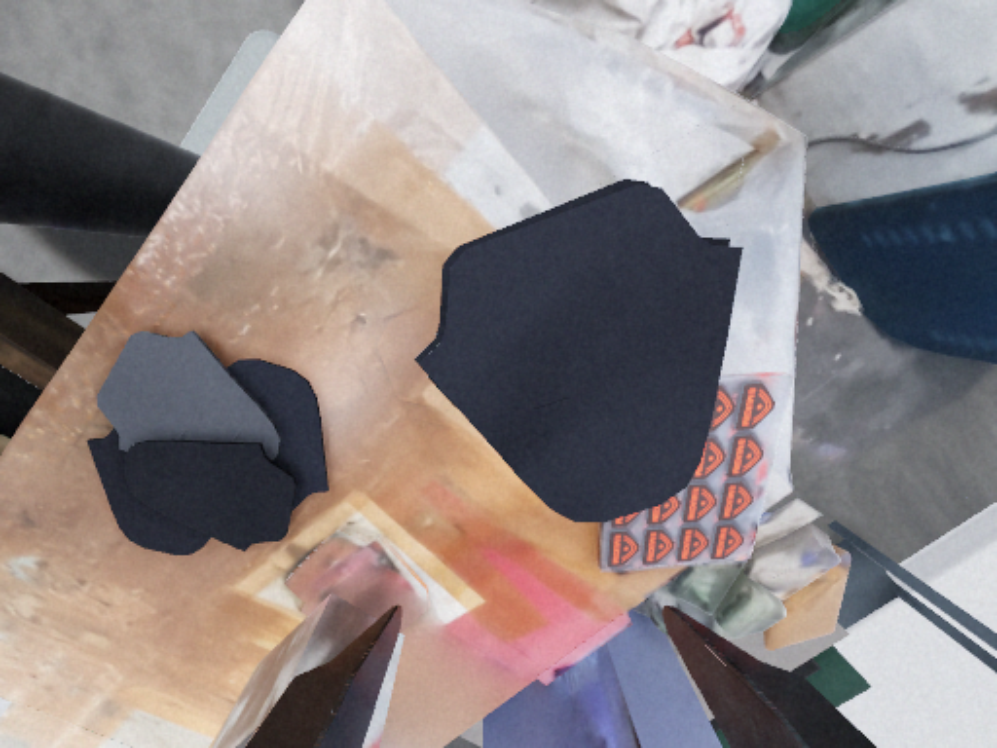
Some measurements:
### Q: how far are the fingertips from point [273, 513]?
roughly 247mm

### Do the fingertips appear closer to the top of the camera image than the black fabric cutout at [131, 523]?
No.

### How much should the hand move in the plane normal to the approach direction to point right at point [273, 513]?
Aligning the claw with point [273, 513] in the gripper's frame takes 191mm left and 30mm down.

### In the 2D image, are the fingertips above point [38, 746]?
Yes.

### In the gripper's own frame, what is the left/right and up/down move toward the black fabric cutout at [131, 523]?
It's 308mm left and 39mm down in the gripper's frame.

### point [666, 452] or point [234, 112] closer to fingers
Point [666, 452] is the closer one.

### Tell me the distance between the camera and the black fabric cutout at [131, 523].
It's about 262mm away.

